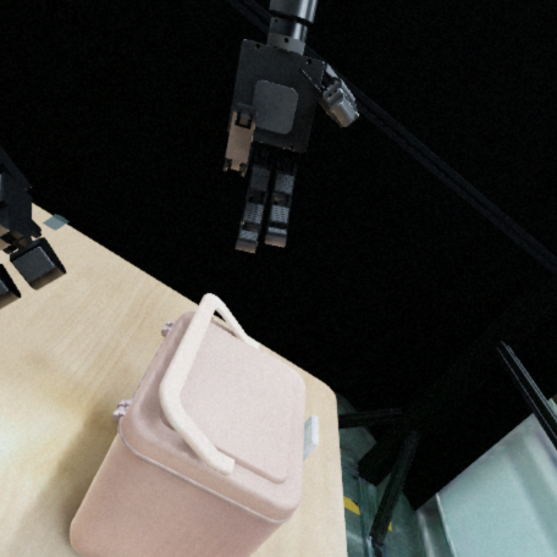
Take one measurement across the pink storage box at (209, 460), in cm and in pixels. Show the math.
True size ≈ 15.9 cm
Opposite edges: (117, 406), (295, 510)
Size in pixels = √((295 − 117)² + (510 − 406)²) = 206 px
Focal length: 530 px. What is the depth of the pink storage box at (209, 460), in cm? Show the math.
Distance = focal length × true size ÷ size in pixels = 530 × 15.9 ÷ 206 = 40.9 cm
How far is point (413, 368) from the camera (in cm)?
208.9
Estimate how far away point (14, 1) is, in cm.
148.7
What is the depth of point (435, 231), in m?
1.803
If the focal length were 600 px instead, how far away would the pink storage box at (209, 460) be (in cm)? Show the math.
Distance = focal length × true size ÷ size in pixels = 600 × 15.9 ÷ 206 = 46.3 cm
